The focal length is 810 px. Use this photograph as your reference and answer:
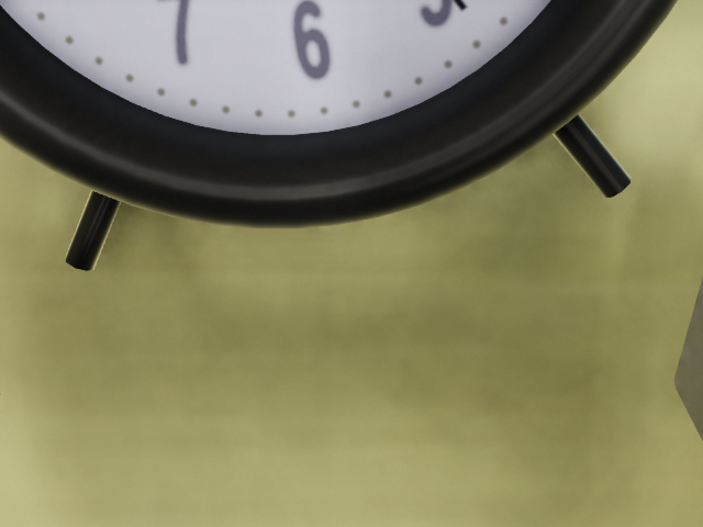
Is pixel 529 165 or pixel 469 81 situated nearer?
pixel 469 81

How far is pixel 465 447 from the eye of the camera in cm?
13.7

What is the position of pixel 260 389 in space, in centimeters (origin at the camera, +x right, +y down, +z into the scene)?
(-1.5, 2.1, 13.3)

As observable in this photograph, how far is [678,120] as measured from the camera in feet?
0.382

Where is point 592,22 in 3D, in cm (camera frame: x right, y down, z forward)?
(2.2, -2.2, 7.5)

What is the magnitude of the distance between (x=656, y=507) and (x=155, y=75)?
11.3cm

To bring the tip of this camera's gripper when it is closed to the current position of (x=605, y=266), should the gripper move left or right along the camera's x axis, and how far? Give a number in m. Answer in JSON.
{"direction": "right", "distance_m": 0.041}

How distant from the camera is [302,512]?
14.2 cm

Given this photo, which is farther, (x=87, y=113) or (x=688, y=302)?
(x=688, y=302)

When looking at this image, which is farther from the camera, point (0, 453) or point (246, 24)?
point (0, 453)

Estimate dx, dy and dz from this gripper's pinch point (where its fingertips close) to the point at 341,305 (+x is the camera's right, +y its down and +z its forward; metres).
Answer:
(0.000, 0.002, 0.047)

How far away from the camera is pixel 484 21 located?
0.081m

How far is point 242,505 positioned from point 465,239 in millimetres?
61

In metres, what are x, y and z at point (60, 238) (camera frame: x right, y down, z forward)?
(-0.044, -0.004, 0.122)

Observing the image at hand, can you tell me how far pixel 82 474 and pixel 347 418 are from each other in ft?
0.153

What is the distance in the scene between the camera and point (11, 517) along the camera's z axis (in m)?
0.142

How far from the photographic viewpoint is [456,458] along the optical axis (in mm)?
138

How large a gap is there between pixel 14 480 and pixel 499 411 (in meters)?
0.083

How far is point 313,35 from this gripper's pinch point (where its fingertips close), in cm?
2.8

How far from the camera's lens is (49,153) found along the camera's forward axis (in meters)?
0.078

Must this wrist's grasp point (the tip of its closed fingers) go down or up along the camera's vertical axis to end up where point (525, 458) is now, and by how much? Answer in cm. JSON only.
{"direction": "down", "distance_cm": 2.8}

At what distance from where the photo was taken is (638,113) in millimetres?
116

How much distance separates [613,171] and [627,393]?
5.5 cm

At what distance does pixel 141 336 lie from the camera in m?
0.129

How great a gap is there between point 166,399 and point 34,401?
0.022 meters
